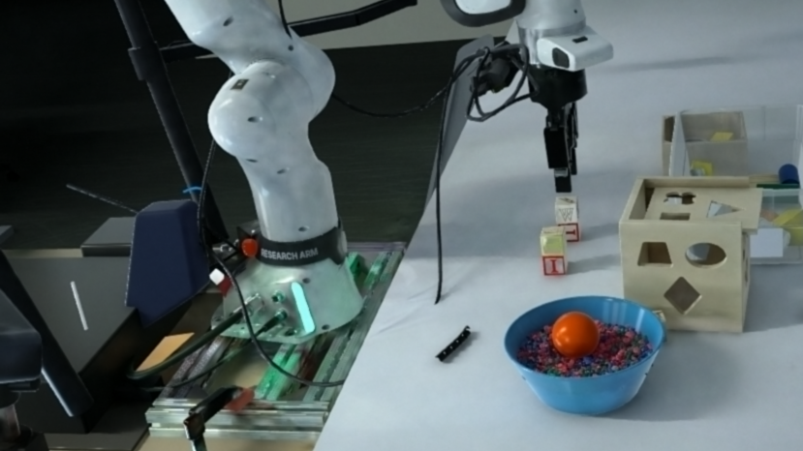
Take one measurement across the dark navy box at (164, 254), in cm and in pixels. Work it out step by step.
True span ≈ 16.4 cm
Edges: (160, 201), (169, 312)
Span in the image = sqrt((169 - 160)^2 + (312 - 201)^2) = 111 px
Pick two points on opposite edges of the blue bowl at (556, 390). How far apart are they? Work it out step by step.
True span ≈ 16.4 cm
Edges: (507, 354), (656, 354)
Span in the image = 656 - 507 = 149 px
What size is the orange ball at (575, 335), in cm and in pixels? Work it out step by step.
True span ≈ 5.2 cm
Edges: (559, 318), (592, 352)
Span in the image = sqrt((592 - 559)^2 + (352 - 318)^2) = 47 px
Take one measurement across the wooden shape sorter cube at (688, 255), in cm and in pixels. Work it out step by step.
True span ≈ 19.6 cm
Edges: (685, 329), (692, 176)
Span in the image = sqrt((692 - 685)^2 + (329 - 176)^2) = 153 px
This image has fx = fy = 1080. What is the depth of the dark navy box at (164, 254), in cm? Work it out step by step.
Distance = focal length * true span / span in the image = 1080 * 16.4 / 111 = 159.6 cm
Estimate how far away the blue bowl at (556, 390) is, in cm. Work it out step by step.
Distance = focal length * true span / span in the image = 1080 * 16.4 / 149 = 118.9 cm
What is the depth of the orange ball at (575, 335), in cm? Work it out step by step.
Distance = focal length * true span / span in the image = 1080 * 5.2 / 47 = 119.5 cm
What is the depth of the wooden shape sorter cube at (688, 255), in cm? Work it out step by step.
Distance = focal length * true span / span in the image = 1080 * 19.6 / 153 = 138.4 cm
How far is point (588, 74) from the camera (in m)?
2.268
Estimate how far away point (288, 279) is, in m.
1.514
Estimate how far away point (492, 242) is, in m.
1.576
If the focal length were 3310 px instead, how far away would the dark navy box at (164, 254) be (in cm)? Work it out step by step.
Distance = focal length * true span / span in the image = 3310 * 16.4 / 111 = 489.0 cm
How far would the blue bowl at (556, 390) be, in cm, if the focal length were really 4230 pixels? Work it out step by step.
Distance = focal length * true span / span in the image = 4230 * 16.4 / 149 = 465.6 cm
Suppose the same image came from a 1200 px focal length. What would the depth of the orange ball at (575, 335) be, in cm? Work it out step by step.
Distance = focal length * true span / span in the image = 1200 * 5.2 / 47 = 132.8 cm
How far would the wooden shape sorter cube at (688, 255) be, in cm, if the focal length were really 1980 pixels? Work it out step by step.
Distance = focal length * true span / span in the image = 1980 * 19.6 / 153 = 253.6 cm
